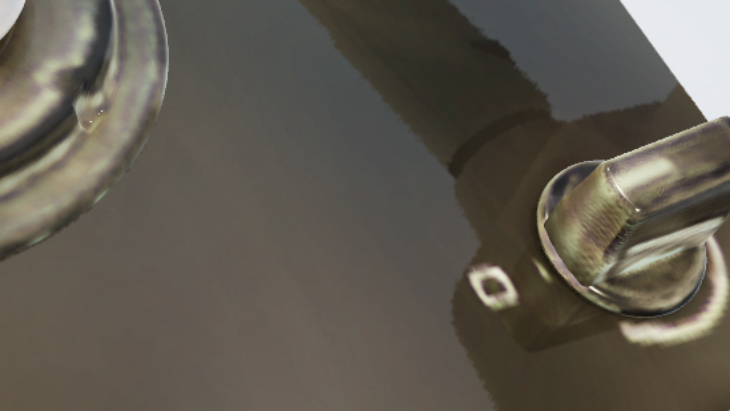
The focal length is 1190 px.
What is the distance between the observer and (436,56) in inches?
13.02

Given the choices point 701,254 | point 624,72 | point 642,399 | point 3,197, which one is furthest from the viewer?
point 624,72

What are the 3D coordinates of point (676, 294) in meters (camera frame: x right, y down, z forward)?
(0.077, 0.022, 0.298)

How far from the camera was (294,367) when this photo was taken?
258 millimetres

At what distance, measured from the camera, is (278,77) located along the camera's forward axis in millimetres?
309

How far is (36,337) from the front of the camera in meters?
0.245

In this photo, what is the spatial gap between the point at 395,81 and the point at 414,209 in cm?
4.2

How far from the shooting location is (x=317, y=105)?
0.307 metres

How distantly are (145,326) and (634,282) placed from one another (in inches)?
4.75

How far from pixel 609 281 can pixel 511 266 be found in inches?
0.95

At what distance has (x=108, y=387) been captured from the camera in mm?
243

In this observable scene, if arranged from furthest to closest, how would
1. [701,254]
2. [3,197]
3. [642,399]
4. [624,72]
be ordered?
[624,72]
[701,254]
[642,399]
[3,197]

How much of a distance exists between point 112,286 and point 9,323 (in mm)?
24

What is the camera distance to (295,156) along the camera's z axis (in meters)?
0.294

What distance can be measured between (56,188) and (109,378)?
4.7 cm

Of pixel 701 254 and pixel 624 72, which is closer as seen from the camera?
pixel 701 254

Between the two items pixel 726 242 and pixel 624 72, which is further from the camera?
pixel 624 72

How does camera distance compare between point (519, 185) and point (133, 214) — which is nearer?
point (133, 214)

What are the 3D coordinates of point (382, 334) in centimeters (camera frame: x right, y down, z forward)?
(0.4, 2.9, 27.0)

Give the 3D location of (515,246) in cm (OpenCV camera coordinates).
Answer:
(3.7, 1.0, 29.8)

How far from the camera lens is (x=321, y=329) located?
0.874 feet

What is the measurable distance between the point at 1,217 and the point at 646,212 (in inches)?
5.63

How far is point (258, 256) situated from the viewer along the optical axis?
10.76 inches
